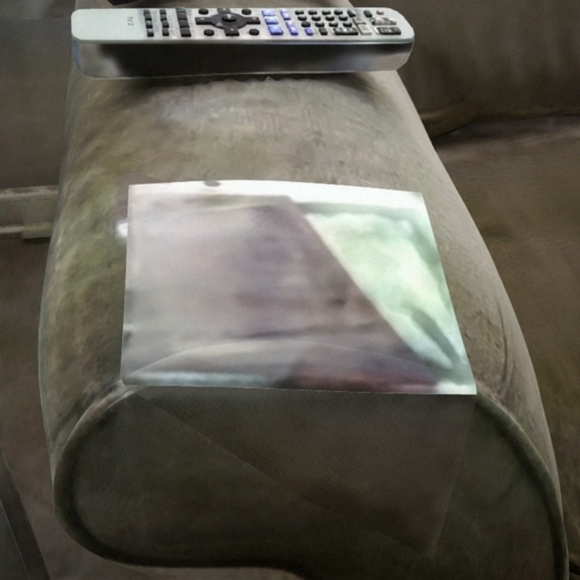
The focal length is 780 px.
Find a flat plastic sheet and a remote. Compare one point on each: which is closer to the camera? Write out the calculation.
Flat plastic sheet: pixel (311, 365), depth ~ 31.0 cm
Remote: pixel (96, 47), depth ~ 44.3 cm
Comparison: 31.0 < 44.3
Closer: flat plastic sheet
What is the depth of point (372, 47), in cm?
47.5
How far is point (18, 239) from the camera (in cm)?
151.6
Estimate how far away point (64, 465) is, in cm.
33.6
